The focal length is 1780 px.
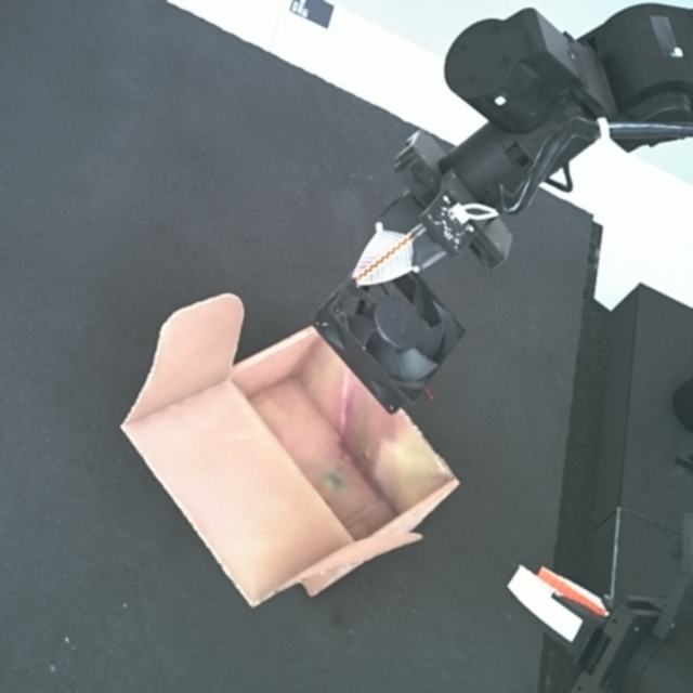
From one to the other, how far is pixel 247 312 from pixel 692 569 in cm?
59.7

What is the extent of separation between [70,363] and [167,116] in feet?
0.976

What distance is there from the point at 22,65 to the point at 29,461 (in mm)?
398

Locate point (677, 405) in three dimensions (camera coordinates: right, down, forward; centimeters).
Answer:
(30.5, 5.4, 164.0)

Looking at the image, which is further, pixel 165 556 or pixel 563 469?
pixel 563 469

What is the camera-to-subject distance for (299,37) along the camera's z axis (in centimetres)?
176.9

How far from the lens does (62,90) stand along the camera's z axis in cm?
157.6

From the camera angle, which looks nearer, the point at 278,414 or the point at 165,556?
the point at 165,556

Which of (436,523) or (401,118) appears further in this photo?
(401,118)

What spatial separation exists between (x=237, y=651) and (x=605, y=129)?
493 mm

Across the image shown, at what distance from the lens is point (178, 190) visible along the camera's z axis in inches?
61.98

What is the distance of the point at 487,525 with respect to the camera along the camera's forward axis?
152.8cm

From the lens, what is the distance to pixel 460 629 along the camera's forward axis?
4.782 ft

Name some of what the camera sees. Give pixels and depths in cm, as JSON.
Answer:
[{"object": "cooling fan", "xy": [365, 348], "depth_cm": 127.4}, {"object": "open cardboard box", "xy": [304, 435], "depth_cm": 148.8}]

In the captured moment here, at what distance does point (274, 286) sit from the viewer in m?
1.565

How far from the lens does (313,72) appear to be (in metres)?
1.751

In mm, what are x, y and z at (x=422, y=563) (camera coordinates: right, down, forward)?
(63, 180, 1476)

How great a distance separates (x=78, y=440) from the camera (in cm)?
139.1
